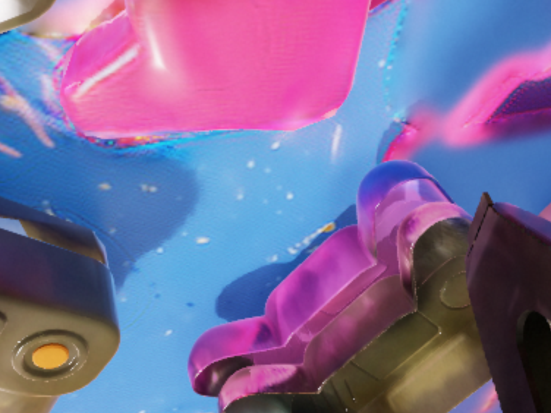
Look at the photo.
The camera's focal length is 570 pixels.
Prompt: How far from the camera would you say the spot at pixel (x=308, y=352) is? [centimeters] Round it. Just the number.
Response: 22

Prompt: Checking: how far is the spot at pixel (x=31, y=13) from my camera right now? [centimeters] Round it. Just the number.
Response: 10

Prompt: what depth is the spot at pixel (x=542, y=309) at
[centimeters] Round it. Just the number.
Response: 8

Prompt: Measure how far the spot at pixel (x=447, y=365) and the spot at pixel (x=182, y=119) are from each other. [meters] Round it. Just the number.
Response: 0.16

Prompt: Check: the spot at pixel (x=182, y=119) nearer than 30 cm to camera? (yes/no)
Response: yes

